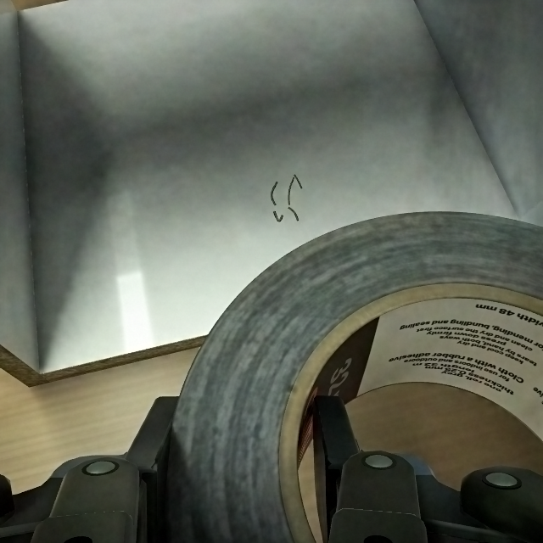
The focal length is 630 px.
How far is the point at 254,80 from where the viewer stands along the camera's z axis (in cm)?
43.5

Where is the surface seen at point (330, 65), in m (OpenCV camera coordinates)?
(0.041, -0.141, 0.436)

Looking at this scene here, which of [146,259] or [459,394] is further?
[146,259]

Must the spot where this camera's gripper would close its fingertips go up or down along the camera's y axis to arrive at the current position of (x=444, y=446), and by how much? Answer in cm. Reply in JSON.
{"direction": "down", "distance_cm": 5.3}

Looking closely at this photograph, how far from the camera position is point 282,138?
0.411m

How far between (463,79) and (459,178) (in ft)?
0.222

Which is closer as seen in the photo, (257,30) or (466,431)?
(466,431)

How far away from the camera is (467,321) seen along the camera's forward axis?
0.508 ft

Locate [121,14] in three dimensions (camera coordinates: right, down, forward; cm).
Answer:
(-11.1, -19.1, 47.1)

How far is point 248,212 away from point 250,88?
3.88 inches

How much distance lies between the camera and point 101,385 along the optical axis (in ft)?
1.187

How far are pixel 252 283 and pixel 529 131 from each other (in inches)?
9.75

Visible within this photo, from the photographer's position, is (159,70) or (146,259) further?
(159,70)

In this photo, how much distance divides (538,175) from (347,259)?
22.9cm

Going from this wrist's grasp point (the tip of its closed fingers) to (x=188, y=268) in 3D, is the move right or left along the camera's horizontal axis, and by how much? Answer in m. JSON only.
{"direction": "left", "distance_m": 0.044}

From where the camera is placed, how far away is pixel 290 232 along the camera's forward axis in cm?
38.0

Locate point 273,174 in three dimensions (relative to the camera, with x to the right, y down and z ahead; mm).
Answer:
(1, -61, 399)

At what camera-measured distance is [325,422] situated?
0.419 ft

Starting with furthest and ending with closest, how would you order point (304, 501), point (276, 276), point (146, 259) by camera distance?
point (146, 259) > point (304, 501) > point (276, 276)

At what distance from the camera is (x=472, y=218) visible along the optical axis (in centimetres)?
15.9

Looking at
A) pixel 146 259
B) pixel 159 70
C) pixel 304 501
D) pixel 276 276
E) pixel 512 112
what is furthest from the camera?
pixel 159 70

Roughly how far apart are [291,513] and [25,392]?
28.5 centimetres

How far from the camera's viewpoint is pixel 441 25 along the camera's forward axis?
1.374ft

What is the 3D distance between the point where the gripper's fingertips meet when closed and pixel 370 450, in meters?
0.203

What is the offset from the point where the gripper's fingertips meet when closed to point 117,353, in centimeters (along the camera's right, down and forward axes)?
(-8.1, 0.6, 20.3)

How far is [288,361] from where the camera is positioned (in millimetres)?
136

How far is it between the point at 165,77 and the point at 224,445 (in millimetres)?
364
